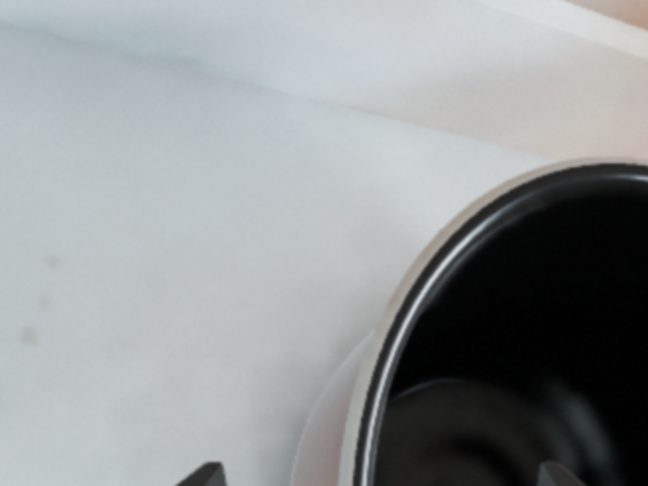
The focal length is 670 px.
<question>So how far away from us is the surface at [232, 375] in this picture, in inches? Round it. Spell it out.</question>
<answer>Twelve inches</answer>
<question>Determine the distance from the surface at [503, 2] to the surface at [158, 226]. Report lengths in inches. Round it. Spell it out.</question>
<answer>Seven inches</answer>
<question>Camera-to-surface at [473, 367] range, in inches? Round it. Spell it out.</question>
<answer>Thirteen inches</answer>
<question>What's the distance from my viewpoint to the surface at [180, 182], in inches? Round it. Spell it out.</question>
<answer>Thirteen inches</answer>
